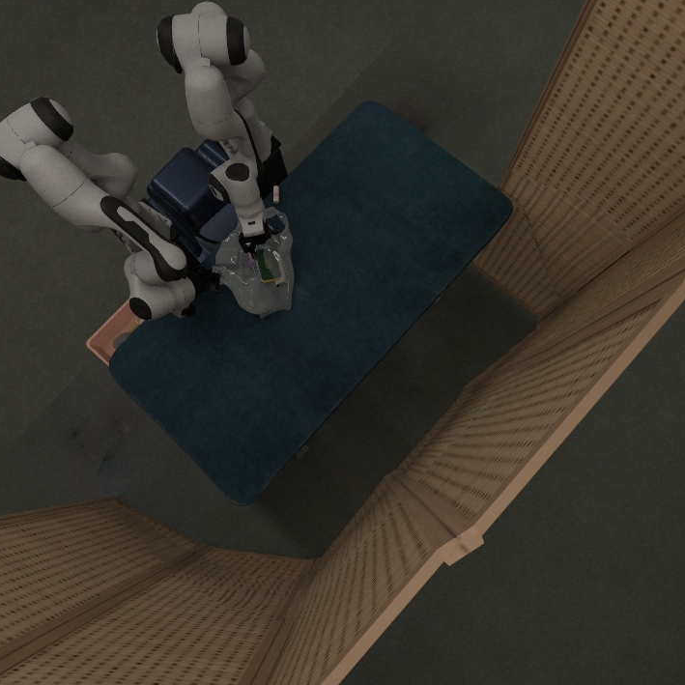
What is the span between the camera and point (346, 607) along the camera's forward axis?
89.9cm

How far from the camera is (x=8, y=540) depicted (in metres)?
1.518

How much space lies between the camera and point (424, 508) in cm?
97.1

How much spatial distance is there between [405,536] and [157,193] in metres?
1.532

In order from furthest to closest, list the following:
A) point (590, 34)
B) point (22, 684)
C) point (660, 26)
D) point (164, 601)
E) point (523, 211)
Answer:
point (523, 211) → point (164, 601) → point (590, 34) → point (660, 26) → point (22, 684)

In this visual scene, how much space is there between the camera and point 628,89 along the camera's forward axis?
3.859ft

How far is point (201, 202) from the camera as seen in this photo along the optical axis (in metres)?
1.855

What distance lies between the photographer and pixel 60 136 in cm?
117.3

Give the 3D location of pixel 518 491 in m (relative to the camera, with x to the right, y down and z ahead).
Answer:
(0.221, 0.188, 0.641)

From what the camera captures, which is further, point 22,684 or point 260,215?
point 260,215

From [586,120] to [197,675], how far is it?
1.590 meters

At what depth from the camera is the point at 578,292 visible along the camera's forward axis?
6.382 feet

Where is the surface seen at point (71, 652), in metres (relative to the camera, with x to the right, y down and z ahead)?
(-0.587, 0.673, 1.074)

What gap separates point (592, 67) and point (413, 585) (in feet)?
3.958

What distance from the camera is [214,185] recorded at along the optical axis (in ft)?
4.917

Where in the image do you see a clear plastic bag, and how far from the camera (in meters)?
[238,267], 1.785 meters

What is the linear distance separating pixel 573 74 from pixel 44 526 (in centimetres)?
210.9

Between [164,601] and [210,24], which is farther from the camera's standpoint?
[164,601]
